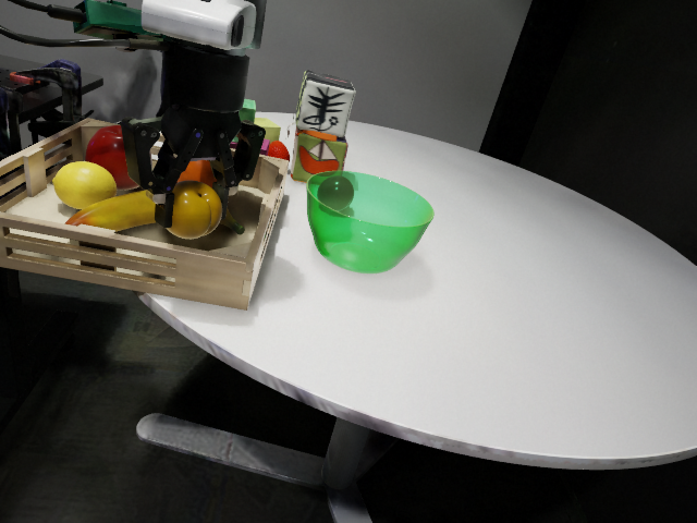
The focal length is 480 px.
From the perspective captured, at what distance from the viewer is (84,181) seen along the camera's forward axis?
51.2cm

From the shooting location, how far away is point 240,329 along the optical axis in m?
0.433

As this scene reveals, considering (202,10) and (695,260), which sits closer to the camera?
(202,10)

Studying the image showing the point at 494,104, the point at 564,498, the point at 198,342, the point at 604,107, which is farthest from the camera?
the point at 494,104

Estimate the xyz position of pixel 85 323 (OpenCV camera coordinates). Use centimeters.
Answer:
(-78.9, 18.5, 144.0)

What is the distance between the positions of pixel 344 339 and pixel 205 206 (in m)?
0.191

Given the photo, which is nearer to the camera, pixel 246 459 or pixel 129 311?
pixel 246 459

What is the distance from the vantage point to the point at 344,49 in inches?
64.34

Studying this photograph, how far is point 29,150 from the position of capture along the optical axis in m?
0.533

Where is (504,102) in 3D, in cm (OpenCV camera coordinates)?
(57.6, -58.4, 176.9)

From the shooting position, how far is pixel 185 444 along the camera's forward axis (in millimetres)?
1147

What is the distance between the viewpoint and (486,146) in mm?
1848

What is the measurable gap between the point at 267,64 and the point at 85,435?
1.243 m

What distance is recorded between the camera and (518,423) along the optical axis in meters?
0.408

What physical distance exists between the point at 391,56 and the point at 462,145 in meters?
0.429

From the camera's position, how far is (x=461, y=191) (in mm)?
925

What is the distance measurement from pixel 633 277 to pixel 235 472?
0.934 metres
